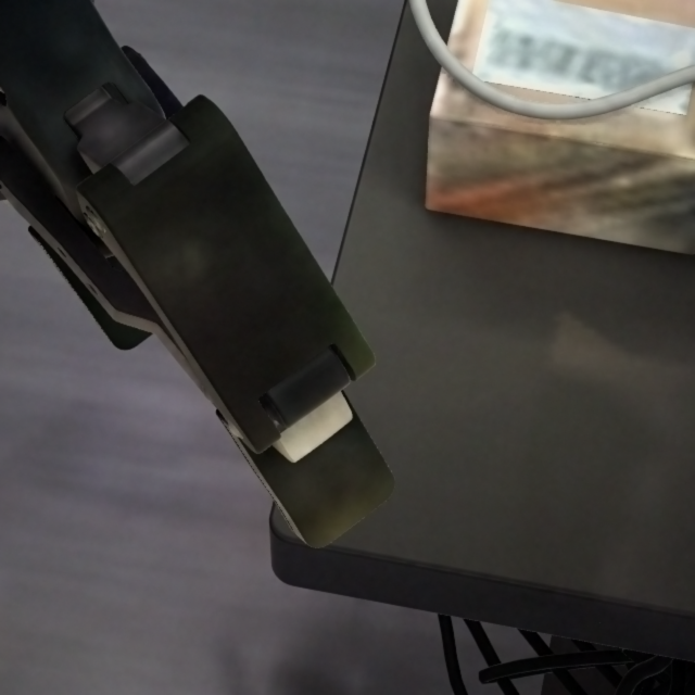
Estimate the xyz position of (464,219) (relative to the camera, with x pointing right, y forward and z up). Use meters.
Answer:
(0.039, 0.798, 0.043)

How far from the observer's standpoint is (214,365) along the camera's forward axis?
0.396 m

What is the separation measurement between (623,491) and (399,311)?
0.318ft

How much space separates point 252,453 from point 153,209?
7.1 cm

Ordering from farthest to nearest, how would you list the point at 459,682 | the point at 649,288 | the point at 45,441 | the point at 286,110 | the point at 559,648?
the point at 286,110 → the point at 45,441 → the point at 559,648 → the point at 459,682 → the point at 649,288

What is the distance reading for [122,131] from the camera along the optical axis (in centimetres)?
39.6

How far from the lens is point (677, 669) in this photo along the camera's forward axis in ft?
2.516

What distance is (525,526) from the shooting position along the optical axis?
2.405 feet

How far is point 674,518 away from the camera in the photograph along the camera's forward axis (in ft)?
2.410

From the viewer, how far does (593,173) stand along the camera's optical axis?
76.3 cm

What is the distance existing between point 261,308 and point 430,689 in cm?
111.7

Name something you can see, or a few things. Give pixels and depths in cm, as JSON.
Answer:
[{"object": "small box", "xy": [643, 152], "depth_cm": 75.0}, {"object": "light grey cable", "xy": [433, 36], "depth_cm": 77.0}]

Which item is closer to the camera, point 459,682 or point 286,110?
point 459,682

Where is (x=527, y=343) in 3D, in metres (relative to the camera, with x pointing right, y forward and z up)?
(0.058, 0.770, 0.001)

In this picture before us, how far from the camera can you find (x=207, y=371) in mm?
396

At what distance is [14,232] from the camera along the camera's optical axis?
168.1 centimetres

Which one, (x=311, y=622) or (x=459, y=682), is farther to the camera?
(x=311, y=622)

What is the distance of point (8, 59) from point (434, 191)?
1.319 ft
